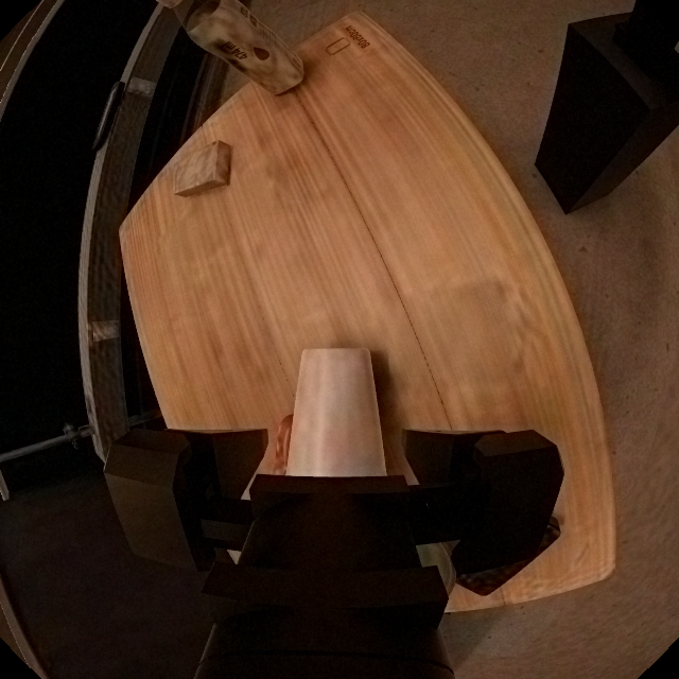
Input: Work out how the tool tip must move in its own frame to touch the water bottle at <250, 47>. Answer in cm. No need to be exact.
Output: left: 9 cm, up: 37 cm and forward: 7 cm
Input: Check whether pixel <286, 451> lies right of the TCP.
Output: no
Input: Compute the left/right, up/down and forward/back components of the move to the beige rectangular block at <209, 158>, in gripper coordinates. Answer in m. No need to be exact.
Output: left: 0.17 m, up: 0.28 m and forward: 0.18 m
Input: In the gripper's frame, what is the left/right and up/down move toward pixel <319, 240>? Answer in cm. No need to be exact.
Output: left: 2 cm and up: 15 cm
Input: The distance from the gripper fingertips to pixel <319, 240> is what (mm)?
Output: 204 mm
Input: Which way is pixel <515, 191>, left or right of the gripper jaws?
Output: right
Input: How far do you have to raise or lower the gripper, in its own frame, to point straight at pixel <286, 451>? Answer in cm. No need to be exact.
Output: down: 7 cm
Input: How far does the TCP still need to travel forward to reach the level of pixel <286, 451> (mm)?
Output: 117 mm
